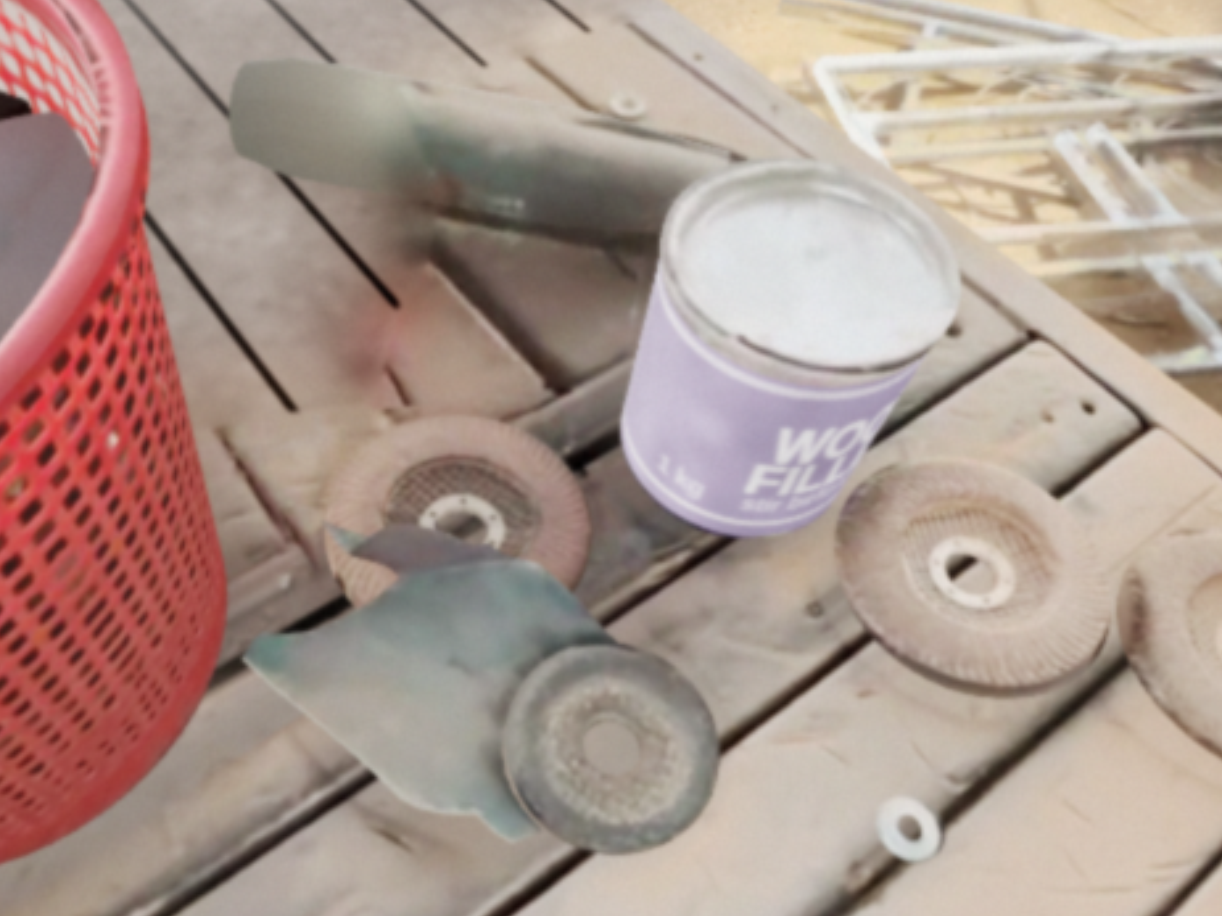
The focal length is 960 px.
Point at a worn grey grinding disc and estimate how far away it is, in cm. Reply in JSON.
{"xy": [690, 732], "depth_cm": 37.8}
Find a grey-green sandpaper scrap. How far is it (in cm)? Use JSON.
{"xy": [447, 716], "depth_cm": 38.2}
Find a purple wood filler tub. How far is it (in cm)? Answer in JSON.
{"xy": [727, 450], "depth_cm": 38.4}
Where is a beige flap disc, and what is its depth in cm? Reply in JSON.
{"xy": [1186, 650], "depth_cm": 40.0}
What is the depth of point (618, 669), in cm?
39.1
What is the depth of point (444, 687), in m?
0.388
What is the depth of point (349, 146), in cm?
50.3
